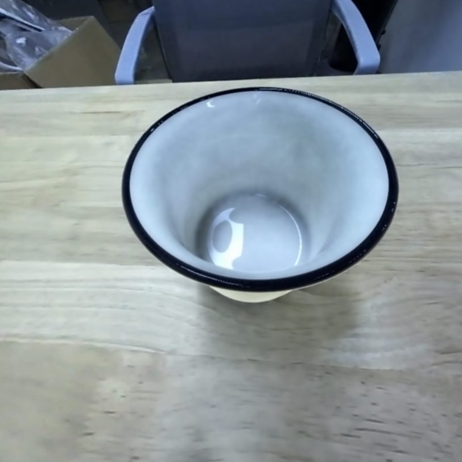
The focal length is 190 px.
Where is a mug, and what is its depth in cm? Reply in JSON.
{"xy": [263, 202], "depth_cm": 14.9}
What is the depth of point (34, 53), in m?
0.962
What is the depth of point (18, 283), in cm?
13.9
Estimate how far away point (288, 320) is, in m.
0.117
